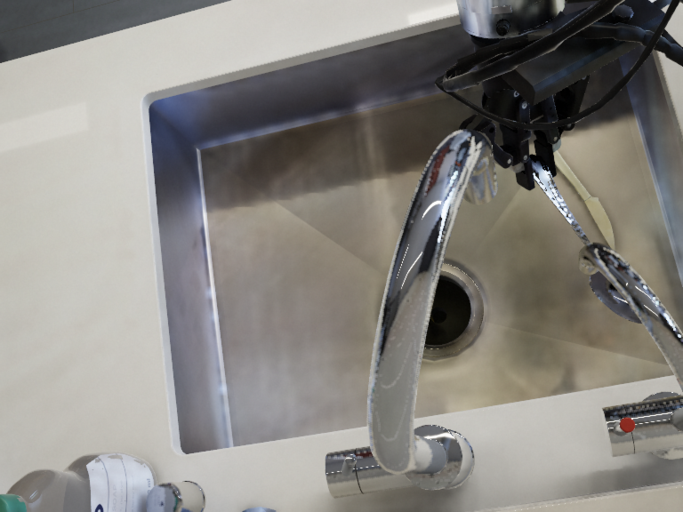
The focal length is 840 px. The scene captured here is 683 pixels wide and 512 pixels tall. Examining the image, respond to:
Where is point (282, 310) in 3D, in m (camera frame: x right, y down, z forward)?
(-0.072, 0.066, 1.012)

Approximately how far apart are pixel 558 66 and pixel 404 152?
39.9cm

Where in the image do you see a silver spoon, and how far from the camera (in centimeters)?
(550, 190), 81.2 centimeters

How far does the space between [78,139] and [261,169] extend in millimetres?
229

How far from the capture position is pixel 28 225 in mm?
935

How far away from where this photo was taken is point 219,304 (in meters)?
1.03

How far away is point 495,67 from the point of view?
59.2 cm

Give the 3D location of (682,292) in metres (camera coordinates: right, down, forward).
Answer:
(0.370, 0.040, 0.905)

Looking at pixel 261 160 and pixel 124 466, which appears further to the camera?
pixel 261 160

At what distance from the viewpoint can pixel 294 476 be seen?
79.5 cm

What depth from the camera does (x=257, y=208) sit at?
105.3 centimetres

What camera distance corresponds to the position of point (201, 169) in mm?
1081

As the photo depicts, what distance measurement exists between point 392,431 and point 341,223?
593 mm

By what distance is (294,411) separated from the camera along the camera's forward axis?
38.45 inches

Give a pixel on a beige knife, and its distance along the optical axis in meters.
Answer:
(600,212), 0.946 meters

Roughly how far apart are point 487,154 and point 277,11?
1.627ft

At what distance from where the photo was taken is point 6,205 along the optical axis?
949 mm

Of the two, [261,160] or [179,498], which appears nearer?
[179,498]

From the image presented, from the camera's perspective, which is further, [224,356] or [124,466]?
[224,356]
